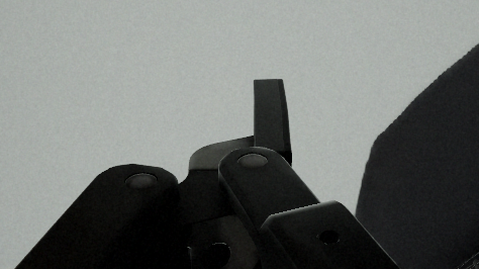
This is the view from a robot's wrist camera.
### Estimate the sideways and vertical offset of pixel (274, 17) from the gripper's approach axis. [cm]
Go 2 centimeters left and 2 centimeters down.

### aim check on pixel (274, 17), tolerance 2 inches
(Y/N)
Y.

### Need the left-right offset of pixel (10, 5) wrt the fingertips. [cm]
Maybe 14 centimeters left.

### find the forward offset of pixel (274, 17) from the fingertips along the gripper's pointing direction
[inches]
6 inches in the pointing direction.

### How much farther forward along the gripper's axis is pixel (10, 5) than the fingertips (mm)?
About 174 millimeters.

